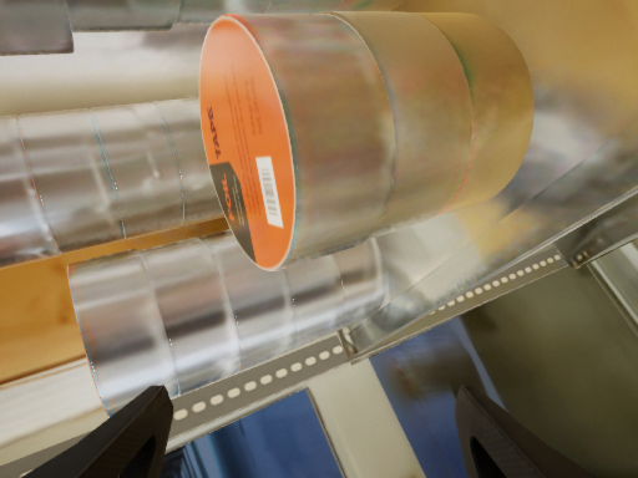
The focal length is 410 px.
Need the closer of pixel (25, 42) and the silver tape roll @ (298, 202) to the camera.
the silver tape roll @ (298, 202)
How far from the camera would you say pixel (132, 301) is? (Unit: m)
approx. 0.293 metres
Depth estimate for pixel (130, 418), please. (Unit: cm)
approx. 10.8 centimetres
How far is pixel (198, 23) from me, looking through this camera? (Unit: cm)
approx. 24.7 centimetres
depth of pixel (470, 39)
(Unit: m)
approx. 0.216 metres
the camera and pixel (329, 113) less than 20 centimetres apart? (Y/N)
Y
